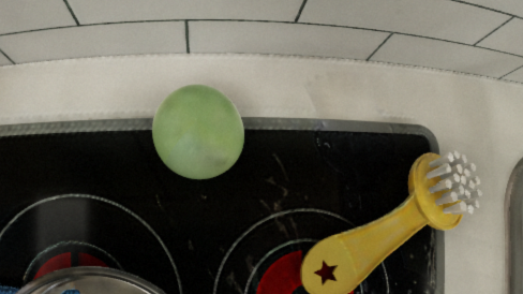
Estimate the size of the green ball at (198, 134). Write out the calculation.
Physical span ≈ 4.0 cm
Endpoints: (182, 86), (212, 177)
Span in the image = sqrt((212 - 182)^2 + (177 - 86)^2) = 96 px
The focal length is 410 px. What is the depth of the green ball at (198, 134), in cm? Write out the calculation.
Distance from the camera = focal length * physical span / span in the image = 410 * 4.0 / 96 = 17.1 cm
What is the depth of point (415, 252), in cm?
20.1
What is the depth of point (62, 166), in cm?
19.2
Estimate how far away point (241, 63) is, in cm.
20.6
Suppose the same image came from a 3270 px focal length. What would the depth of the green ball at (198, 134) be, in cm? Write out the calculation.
Distance from the camera = focal length * physical span / span in the image = 3270 * 4.0 / 96 = 136.2 cm
